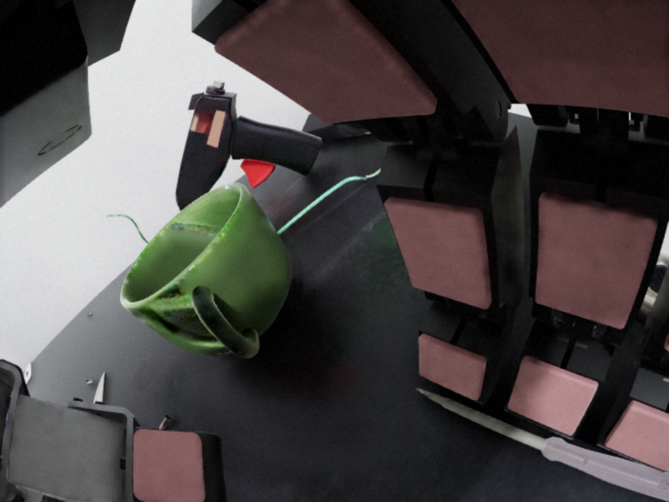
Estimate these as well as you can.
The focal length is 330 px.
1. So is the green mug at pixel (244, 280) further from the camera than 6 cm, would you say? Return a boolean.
True
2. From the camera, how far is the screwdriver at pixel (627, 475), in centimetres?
5.1 cm.
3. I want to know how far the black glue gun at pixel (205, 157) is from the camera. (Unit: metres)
0.296 m.
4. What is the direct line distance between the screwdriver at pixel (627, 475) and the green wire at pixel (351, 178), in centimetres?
24.8 cm.
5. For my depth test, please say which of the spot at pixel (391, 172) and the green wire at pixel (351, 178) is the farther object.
The green wire at pixel (351, 178).
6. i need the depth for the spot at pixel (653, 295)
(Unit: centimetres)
7.8 cm.
